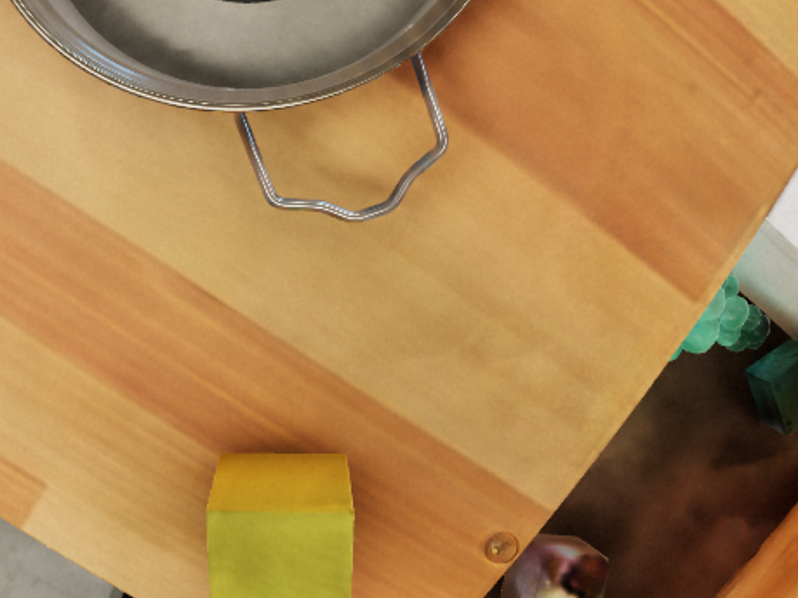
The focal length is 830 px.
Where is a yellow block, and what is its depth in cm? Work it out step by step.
Location: (303, 555)
Edges: (206, 543), (352, 543)
Apparent size = 352 - 206 = 146 px
True size ~ 2.9 cm
Depth = focal length * true size / apparent size = 830 * 2.9 / 146 = 16.5 cm
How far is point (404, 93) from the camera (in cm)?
16.7
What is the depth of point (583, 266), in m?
0.176
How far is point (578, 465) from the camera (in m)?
0.189
